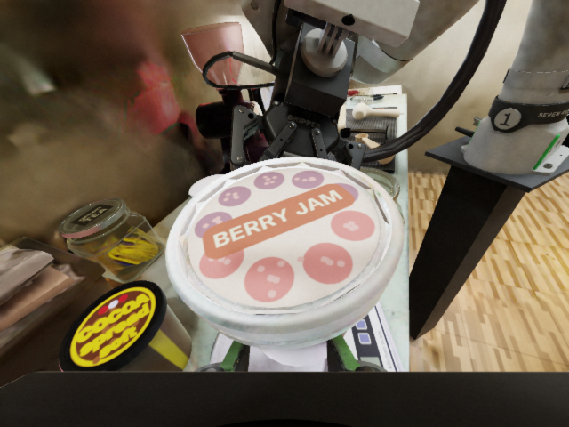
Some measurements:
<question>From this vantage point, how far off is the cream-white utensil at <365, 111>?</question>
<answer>Around 84.6 cm</answer>
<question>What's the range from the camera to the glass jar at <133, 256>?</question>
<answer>Around 39.0 cm</answer>
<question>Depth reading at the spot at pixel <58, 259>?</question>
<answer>Around 28.4 cm</answer>
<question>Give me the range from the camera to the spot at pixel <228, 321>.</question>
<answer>Around 8.2 cm</answer>
